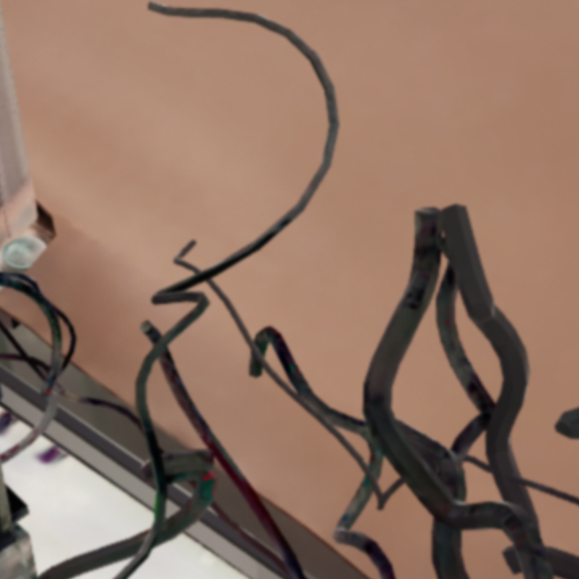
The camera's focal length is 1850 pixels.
Q: depth from camera for the surface at (20, 18)
A: 728 millimetres
Q: Find the depth of the surface at (74, 353).
A: 578 millimetres
Q: what depth is the surface at (444, 89) at
A: 686 millimetres
Q: Work out how far the surface at (449, 155) is from the camera's viewpoint.
A: 659 millimetres
Q: Depth to the surface at (370, 216), please.
A: 636 millimetres
Q: distance camera the surface at (100, 116)
A: 679 millimetres
